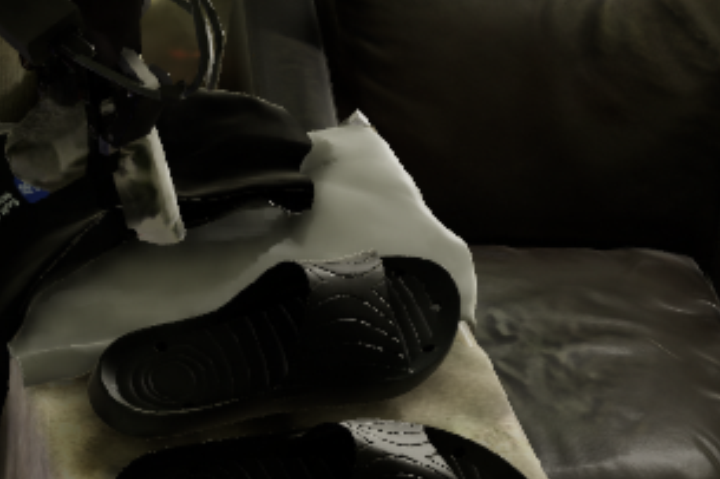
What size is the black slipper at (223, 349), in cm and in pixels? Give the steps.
True size ~ 29.1 cm
Edge pixels: (92, 372), (460, 310)
Size in the image = sqrt((460 - 92)**2 + (372 - 310)**2) = 373 px
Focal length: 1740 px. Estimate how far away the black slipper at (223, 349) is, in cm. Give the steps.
Depth = focal length * true size / size in the image = 1740 * 29.1 / 373 = 135.7 cm
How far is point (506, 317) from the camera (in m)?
2.303
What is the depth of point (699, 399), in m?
2.188
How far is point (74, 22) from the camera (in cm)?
96.1
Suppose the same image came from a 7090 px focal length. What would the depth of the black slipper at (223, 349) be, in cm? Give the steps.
Depth = focal length * true size / size in the image = 7090 * 29.1 / 373 = 553.1 cm
